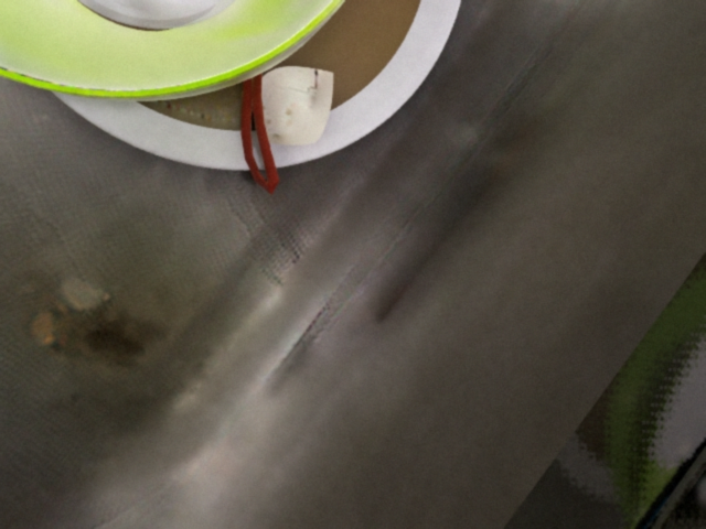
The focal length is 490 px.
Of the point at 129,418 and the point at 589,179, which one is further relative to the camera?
the point at 129,418

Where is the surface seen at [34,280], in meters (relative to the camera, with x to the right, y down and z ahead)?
(-0.127, 0.006, 0.195)

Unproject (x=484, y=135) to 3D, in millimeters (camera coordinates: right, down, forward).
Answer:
(55, -54, 202)

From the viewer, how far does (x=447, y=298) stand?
6.60 inches

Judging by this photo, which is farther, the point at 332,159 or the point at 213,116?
the point at 332,159

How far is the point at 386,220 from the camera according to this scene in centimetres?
20.7

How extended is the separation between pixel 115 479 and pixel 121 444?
1.3cm

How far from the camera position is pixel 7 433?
193 mm

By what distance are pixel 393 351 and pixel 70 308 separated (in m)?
0.132

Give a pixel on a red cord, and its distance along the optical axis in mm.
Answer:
[248,89], 184 mm

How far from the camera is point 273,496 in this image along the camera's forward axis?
0.178 m

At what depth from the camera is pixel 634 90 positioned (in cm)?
15.1

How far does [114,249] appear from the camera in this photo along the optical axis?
0.655ft

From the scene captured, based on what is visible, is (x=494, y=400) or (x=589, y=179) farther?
(x=589, y=179)

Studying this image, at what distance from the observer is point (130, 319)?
20.3cm

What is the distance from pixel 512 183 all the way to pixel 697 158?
2.86 inches

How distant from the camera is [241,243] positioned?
208mm
